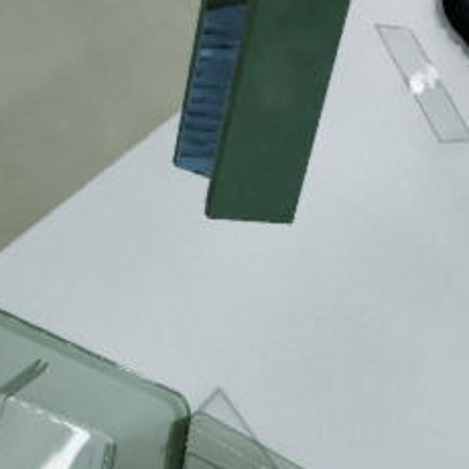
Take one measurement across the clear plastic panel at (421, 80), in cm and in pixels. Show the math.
Actual size ≈ 10.8 cm
Edge pixels: (388, 24), (458, 141)
Size in the image = √((458 − 388)² + (141 − 24)²) = 136 px
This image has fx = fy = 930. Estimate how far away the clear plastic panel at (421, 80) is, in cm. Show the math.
Distance from the camera = focal length × actual size ÷ size in the image = 930 × 10.8 ÷ 136 = 73.9 cm
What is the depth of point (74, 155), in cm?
147.6
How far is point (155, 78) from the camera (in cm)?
169.7
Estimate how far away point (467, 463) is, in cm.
52.9
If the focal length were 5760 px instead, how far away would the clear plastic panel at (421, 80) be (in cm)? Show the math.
Distance from the camera = focal length × actual size ÷ size in the image = 5760 × 10.8 ÷ 136 = 457.4 cm
